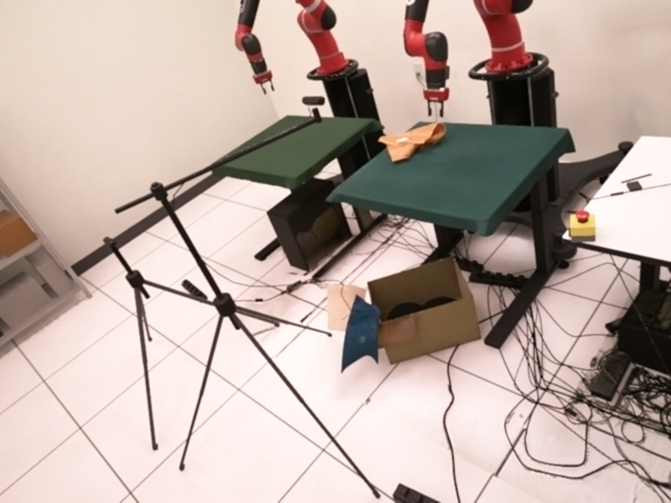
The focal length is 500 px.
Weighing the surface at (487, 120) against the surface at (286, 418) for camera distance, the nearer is the surface at (286, 418).
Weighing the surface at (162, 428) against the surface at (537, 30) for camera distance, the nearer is the surface at (162, 428).
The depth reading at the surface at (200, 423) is 2.35m.
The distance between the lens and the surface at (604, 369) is 1.87m.
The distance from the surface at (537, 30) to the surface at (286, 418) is 2.49m.
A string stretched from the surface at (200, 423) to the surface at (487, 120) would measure 2.59m.
